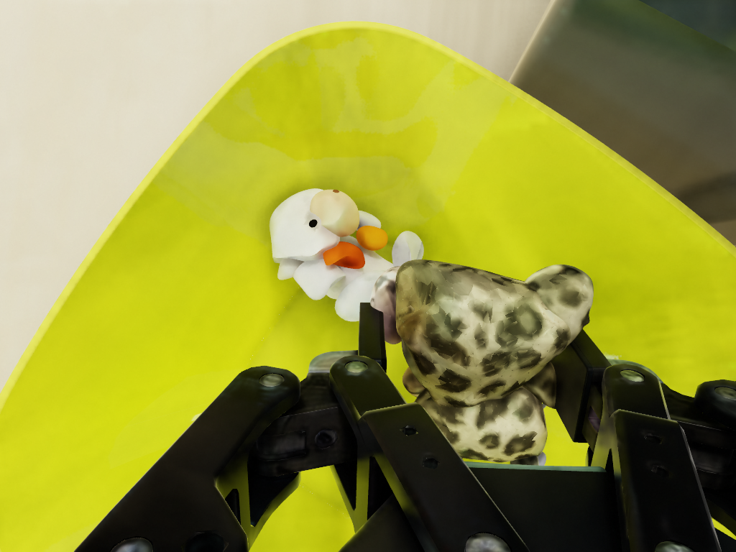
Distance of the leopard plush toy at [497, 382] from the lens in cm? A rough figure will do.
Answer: The depth is 15 cm.
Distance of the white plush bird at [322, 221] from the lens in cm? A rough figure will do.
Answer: The depth is 19 cm.
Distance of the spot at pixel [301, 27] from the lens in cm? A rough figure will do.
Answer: The depth is 25 cm.
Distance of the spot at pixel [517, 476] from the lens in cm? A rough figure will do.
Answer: The depth is 10 cm.
